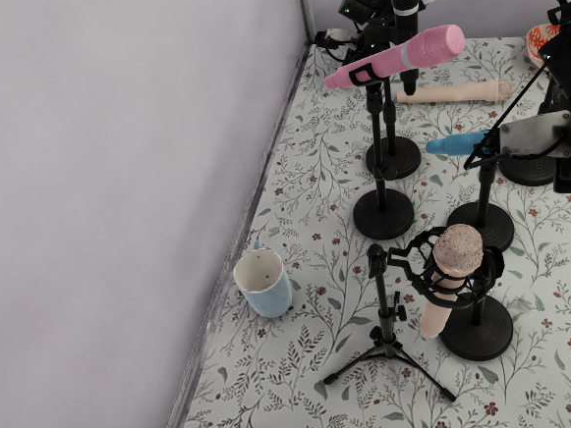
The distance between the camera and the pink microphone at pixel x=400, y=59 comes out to 26.2 in.
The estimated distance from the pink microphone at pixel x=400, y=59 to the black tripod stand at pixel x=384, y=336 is 15.0 in.
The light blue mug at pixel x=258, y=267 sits 35.3 in from the camera.
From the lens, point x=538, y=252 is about 34.4 in away.
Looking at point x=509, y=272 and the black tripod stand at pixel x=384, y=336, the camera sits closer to the black tripod stand at pixel x=384, y=336.
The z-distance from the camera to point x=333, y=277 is 36.6 in.
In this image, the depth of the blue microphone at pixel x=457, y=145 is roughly 30.3 in.
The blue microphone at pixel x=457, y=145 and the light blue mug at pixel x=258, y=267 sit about 14.9 in from each other.
